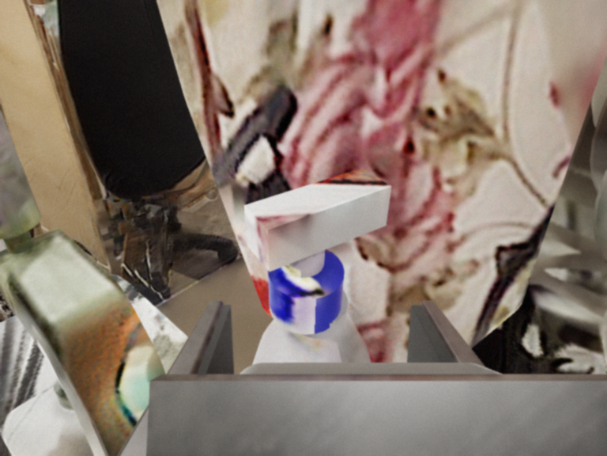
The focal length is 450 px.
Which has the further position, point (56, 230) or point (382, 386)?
point (56, 230)

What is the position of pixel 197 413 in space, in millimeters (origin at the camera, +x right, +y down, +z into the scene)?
(-5, 9, 23)

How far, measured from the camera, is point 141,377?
8.66 inches

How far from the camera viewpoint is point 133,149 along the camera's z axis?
1.082 meters

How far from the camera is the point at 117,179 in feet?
3.591

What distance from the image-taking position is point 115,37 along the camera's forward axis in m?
0.945

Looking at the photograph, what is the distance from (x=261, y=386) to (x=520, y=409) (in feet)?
0.044

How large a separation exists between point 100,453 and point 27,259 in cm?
10.9

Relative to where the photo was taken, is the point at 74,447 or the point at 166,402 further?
the point at 74,447

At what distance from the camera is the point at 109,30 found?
3.053 ft

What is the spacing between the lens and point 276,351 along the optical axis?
186 mm

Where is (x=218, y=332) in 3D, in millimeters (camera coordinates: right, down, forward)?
(-22, 27, 117)

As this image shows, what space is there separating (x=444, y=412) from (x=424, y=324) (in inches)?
4.03

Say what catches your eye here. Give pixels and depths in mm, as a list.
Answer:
- white spray bottle [363,205]: 155 mm

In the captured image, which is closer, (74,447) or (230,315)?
(230,315)

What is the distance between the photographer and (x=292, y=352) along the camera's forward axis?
0.178m

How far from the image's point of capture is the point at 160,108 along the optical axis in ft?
3.575

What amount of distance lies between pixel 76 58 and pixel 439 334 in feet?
3.324
